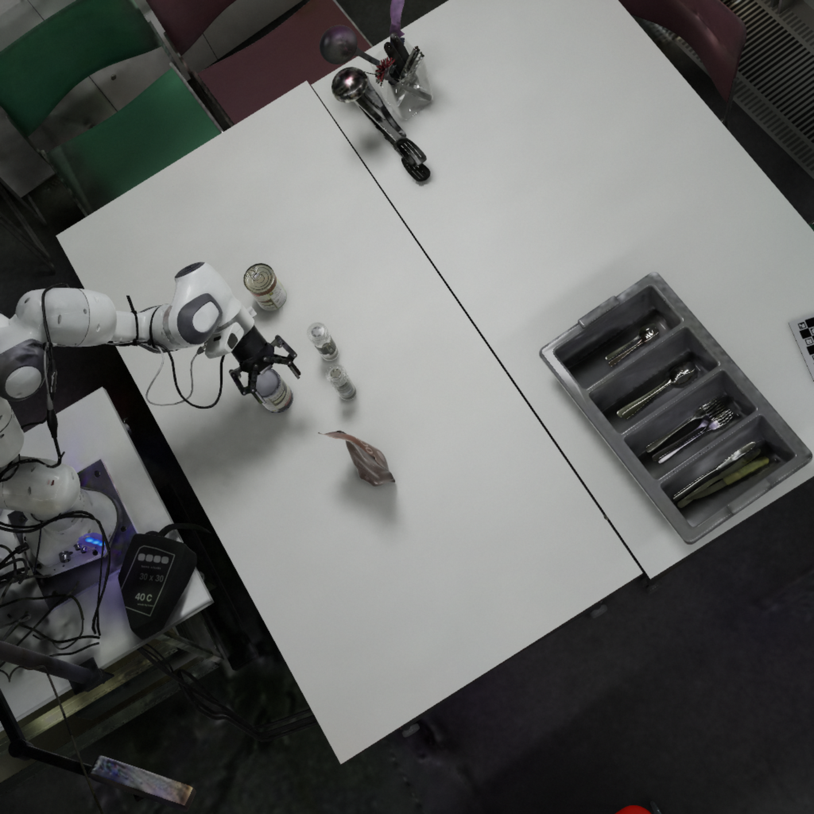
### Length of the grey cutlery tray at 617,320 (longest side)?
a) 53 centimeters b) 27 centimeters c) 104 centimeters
a

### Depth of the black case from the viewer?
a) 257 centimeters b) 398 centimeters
a

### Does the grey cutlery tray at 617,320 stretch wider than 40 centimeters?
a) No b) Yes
a

